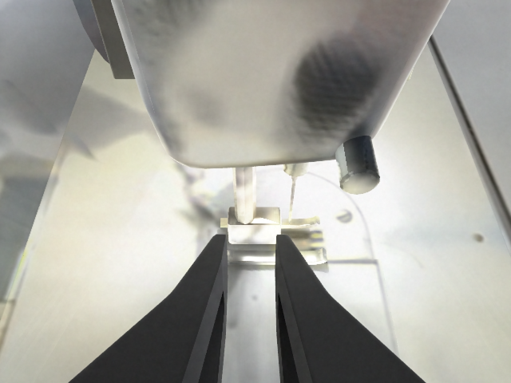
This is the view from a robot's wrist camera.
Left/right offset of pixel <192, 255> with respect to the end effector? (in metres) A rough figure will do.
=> 0.02 left
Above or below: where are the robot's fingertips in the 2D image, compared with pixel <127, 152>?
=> below
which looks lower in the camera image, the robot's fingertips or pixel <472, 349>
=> pixel <472, 349>
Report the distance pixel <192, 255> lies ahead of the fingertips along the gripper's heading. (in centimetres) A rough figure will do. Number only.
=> 3
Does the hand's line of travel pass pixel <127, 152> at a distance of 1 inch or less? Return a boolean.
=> false
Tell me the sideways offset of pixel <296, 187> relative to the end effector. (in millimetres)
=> 17 right
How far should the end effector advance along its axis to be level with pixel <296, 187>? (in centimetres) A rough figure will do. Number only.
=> 6
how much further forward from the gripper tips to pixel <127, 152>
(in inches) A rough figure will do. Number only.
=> 3
